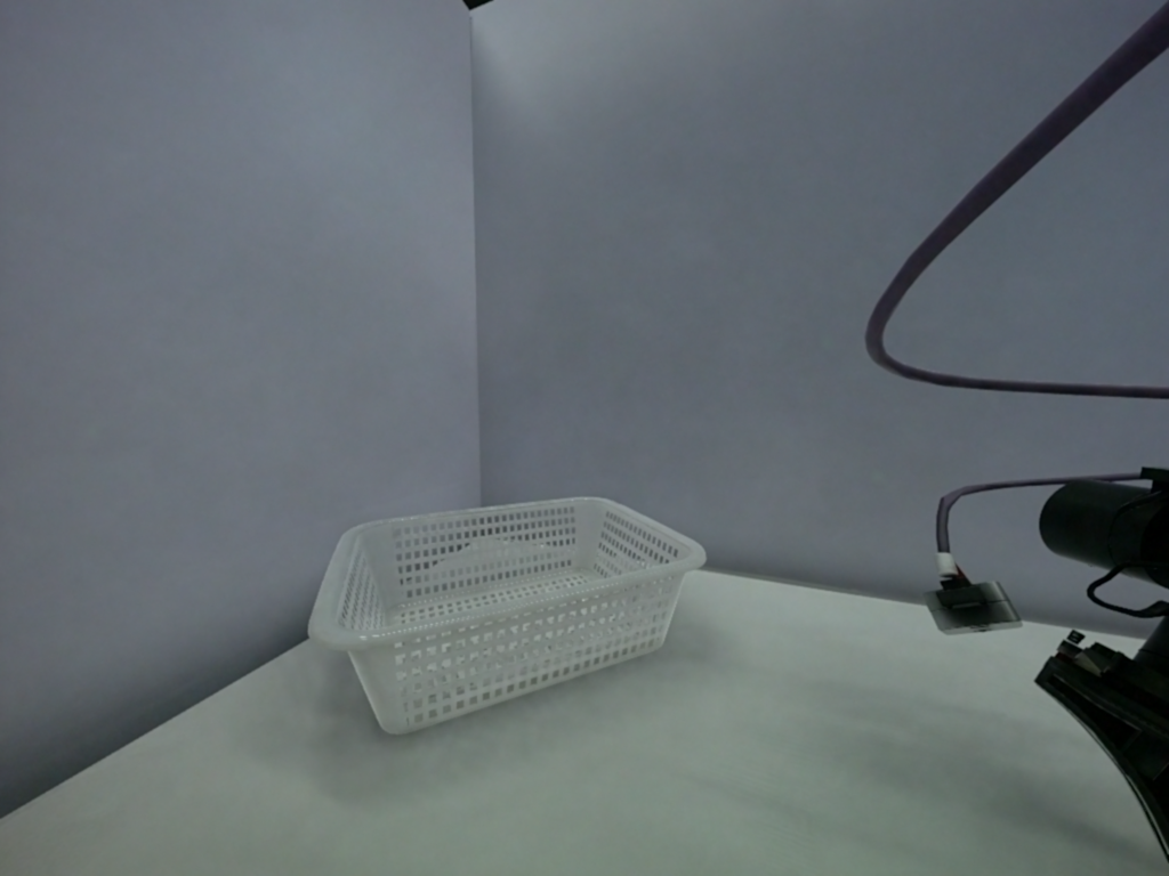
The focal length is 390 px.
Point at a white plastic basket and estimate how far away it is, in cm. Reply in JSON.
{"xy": [379, 676], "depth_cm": 28.1}
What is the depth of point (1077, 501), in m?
0.256
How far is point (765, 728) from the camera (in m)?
0.317
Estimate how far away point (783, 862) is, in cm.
22.6
